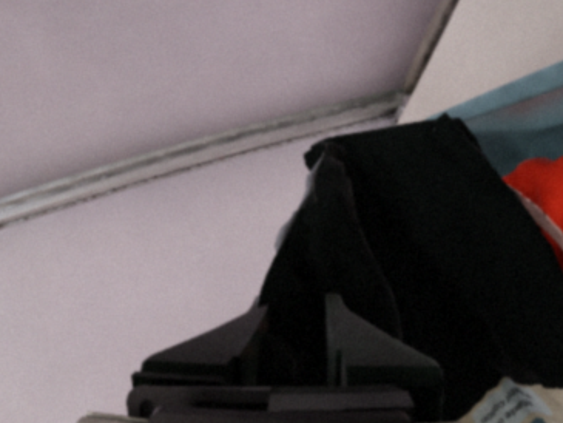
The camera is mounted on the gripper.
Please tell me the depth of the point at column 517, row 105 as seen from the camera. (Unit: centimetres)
The point at column 517, row 105 sits 21.8 cm from the camera.
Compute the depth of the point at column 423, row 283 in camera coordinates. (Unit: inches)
Relative to the camera, the point at column 423, row 283 sits at a depth of 10.0 in.
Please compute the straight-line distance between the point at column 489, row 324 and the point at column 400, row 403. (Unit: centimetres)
Straight-line distance, the point at column 489, row 324 to the point at column 400, row 403: 16.6 cm.
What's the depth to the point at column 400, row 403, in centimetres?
The z-distance from the camera to the point at column 400, row 403 is 9.4 cm.
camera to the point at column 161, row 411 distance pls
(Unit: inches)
The depth of the point at column 161, row 411 is 3.5 in.
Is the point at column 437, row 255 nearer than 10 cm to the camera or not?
nope
